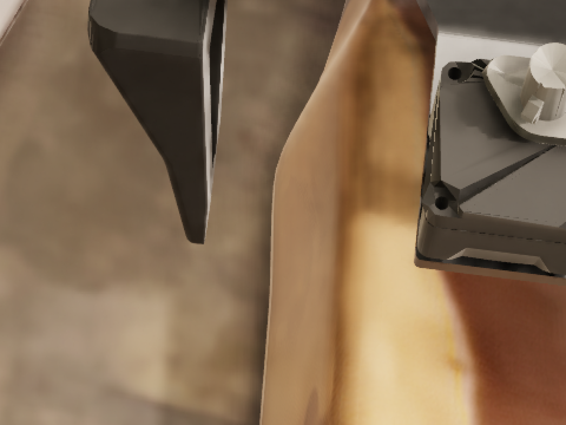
From the camera's point of view, is the point at (497, 195) or the point at (499, 324) farther away? Answer: the point at (499, 324)
Is the point at (486, 103) set back farther from the camera than the point at (369, 360)? Answer: no
What is the true 3D distance from the point at (68, 311) to the point at (497, 195)? Answer: about 18.3 cm
